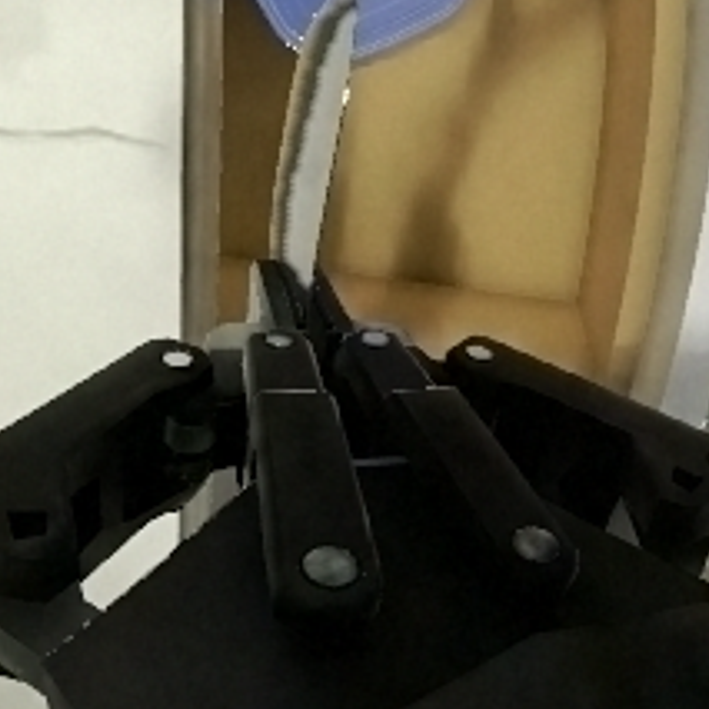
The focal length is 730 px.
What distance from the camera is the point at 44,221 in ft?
0.686

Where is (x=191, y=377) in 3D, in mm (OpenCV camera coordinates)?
(-25, 4, 113)

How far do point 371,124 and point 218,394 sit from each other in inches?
11.28

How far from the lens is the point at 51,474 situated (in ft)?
0.285

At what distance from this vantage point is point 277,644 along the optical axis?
7.3 cm

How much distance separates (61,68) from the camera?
0.188 metres

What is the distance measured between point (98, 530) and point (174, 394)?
0.024 metres

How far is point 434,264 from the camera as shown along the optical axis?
1.307ft

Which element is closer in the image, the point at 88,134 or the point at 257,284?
the point at 257,284

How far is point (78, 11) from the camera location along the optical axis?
7.09 inches

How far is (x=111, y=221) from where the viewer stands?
20.5 cm

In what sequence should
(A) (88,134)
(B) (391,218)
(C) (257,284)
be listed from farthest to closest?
1. (B) (391,218)
2. (A) (88,134)
3. (C) (257,284)

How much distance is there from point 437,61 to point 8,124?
0.232m

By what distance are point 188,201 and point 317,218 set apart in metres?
0.075

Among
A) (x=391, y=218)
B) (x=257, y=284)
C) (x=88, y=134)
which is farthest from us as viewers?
(x=391, y=218)

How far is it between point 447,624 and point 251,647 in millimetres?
22

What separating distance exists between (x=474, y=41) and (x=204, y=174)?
0.665ft

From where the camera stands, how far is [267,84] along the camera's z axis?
0.374 m

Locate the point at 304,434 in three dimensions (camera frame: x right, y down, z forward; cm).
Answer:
(-0.6, 1.0, 9.6)

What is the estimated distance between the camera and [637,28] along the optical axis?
0.862ft

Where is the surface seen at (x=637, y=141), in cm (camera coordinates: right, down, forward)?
(11.4, -7.7, 26.5)
